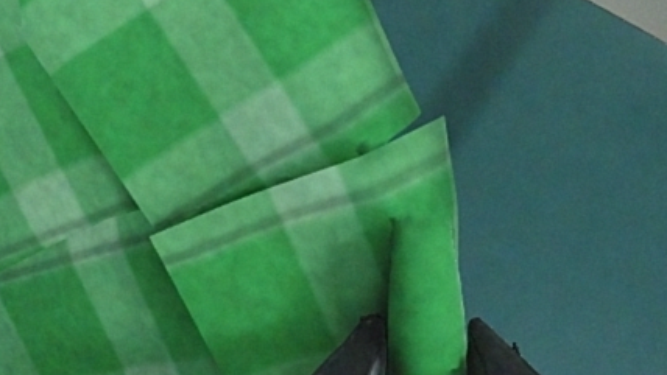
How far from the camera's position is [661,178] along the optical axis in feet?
2.262

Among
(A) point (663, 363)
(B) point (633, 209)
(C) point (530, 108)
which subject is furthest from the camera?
(C) point (530, 108)

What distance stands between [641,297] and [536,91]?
241 millimetres

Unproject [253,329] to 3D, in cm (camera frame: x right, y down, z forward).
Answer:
(-1.6, 2.8, 14.7)

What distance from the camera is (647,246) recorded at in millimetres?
630

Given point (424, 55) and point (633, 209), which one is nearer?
point (633, 209)

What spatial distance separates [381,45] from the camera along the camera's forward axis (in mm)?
144

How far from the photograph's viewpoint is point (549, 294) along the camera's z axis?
57.4 centimetres

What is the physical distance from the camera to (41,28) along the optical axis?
0.502 feet

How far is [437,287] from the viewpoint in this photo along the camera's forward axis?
4.71 inches

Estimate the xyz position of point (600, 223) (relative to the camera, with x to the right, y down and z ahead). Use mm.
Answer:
(239, 32, 635)

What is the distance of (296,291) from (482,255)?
0.459 meters

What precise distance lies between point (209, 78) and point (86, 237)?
46 mm

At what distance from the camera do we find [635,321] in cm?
57.5

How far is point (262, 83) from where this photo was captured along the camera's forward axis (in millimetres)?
147

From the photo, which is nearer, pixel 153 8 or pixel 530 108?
pixel 153 8

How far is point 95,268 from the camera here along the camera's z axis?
6.47 inches

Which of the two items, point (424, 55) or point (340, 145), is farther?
point (424, 55)

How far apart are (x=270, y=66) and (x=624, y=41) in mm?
767

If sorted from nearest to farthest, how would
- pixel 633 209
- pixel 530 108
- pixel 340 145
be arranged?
1. pixel 340 145
2. pixel 633 209
3. pixel 530 108

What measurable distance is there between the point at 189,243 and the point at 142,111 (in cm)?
2.9

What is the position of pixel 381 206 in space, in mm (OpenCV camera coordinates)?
(9, 3, 133)

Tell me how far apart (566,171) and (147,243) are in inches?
22.48
